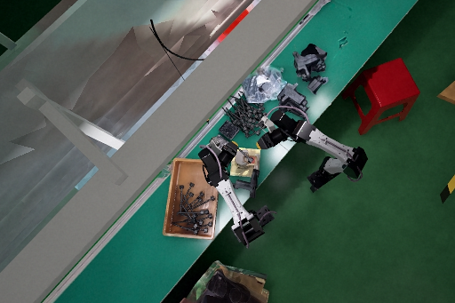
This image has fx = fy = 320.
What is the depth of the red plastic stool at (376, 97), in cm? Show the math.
Real span ≈ 42.9 cm
Edge pixels: (355, 108), (414, 80)
Span in pixels = √((414 − 355)² + (108 − 80)²) = 65 px
Distance from the camera = focal length × real span ÷ span in pixels = 320 × 42.9 ÷ 65 = 211.2 cm
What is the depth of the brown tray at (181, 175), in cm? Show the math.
Real span ≈ 38.9 cm
Edge pixels: (188, 237), (196, 159)
Span in pixels = √((196 − 188)² + (237 − 159)²) = 78 px
Distance from the camera = focal length × real span ÷ span in pixels = 320 × 38.9 ÷ 78 = 159.6 cm
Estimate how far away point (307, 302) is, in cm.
215.7
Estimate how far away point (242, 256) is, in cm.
227.0
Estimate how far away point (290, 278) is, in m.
2.206
